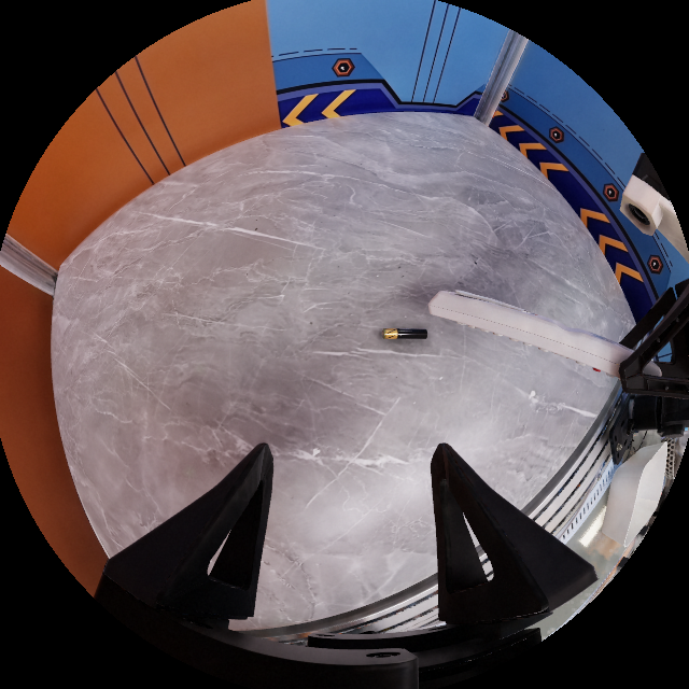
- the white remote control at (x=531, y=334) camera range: 12.2 cm
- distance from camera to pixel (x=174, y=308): 23.1 cm
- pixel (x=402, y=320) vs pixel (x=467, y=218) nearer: pixel (x=402, y=320)
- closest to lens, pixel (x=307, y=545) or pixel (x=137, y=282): pixel (x=307, y=545)
